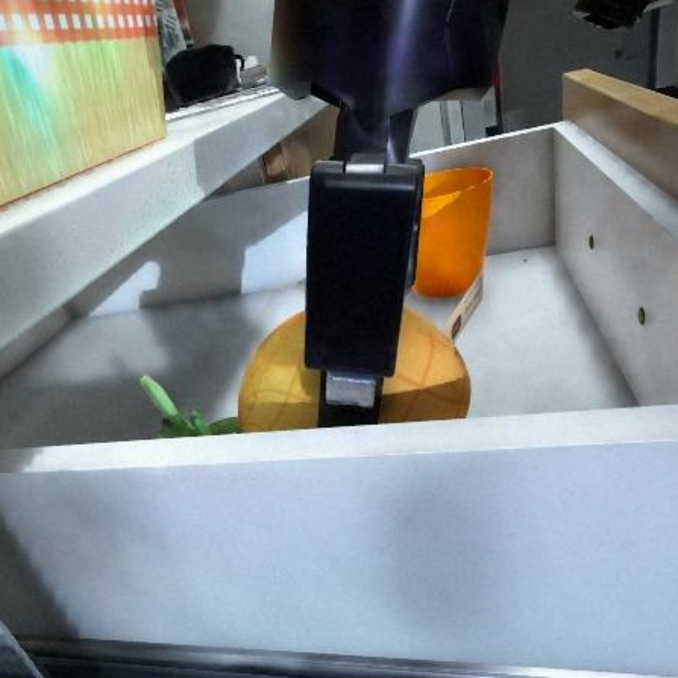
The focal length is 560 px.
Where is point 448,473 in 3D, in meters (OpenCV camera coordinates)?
(0.027, 0.034, 0.141)

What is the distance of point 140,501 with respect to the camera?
163 millimetres

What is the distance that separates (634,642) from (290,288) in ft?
1.376

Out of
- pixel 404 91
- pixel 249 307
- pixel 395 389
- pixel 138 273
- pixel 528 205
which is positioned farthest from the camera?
pixel 138 273

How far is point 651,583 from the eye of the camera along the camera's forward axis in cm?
14.8

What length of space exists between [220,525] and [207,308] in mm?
394

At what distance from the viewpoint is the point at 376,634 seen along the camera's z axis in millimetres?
175

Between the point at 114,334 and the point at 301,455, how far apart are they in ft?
1.427

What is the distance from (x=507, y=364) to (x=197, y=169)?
208 mm

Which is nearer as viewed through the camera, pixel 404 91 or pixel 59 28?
pixel 404 91

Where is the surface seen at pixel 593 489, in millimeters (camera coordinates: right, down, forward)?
(59, 36, 136)

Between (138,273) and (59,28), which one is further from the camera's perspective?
(138,273)

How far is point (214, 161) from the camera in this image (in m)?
0.322

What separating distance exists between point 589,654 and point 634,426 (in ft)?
0.253

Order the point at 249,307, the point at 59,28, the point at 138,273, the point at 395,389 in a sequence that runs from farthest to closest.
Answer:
the point at 138,273, the point at 249,307, the point at 59,28, the point at 395,389

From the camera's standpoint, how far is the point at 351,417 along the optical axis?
200 millimetres

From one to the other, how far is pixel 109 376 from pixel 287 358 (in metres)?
0.286

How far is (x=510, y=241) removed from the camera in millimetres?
496

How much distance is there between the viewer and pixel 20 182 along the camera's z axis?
0.727 feet

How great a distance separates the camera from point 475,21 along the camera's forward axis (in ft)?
0.549

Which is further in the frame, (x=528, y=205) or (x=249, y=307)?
(x=249, y=307)

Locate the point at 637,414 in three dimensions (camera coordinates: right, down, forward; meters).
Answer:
(0.069, 0.018, 0.137)

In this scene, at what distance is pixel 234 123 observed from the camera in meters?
0.360
